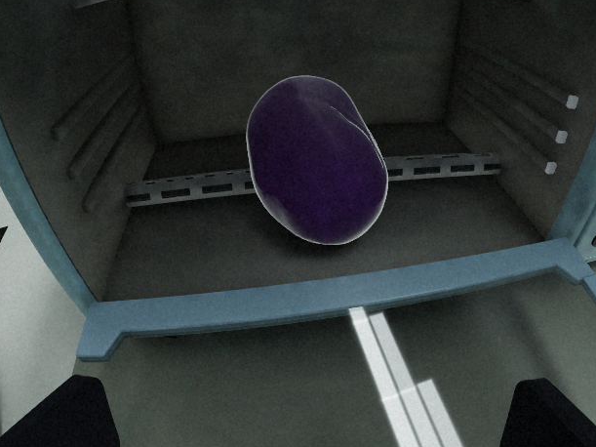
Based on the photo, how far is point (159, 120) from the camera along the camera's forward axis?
0.272 m

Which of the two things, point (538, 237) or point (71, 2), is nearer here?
point (71, 2)

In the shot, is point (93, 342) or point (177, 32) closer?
point (93, 342)

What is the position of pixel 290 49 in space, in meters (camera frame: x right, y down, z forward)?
(-0.007, -0.129, 0.247)

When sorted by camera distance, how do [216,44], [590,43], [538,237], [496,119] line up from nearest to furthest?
[590,43]
[538,237]
[496,119]
[216,44]

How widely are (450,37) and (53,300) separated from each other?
1.178 ft

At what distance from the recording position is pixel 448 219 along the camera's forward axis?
199mm

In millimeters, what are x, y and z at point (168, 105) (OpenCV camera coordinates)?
(-104, -92, 265)

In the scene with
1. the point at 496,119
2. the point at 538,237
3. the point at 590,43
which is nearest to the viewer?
the point at 590,43

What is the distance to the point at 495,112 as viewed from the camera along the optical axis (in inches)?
8.44

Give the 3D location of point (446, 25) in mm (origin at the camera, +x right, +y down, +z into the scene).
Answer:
(115, -158, 241)

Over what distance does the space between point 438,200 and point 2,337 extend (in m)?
0.309

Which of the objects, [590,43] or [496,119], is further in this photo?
[496,119]

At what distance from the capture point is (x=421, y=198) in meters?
0.215

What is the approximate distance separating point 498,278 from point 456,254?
0.119ft

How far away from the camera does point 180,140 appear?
286mm

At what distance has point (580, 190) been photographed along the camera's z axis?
14.6 cm

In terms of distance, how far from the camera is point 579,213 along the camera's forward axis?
5.88 inches

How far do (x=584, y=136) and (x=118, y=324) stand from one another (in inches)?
9.37

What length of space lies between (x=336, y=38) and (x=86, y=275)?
8.92 inches

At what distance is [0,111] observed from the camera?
0.303 feet

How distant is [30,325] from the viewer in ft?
0.637

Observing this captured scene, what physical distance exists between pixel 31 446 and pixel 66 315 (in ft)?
0.646
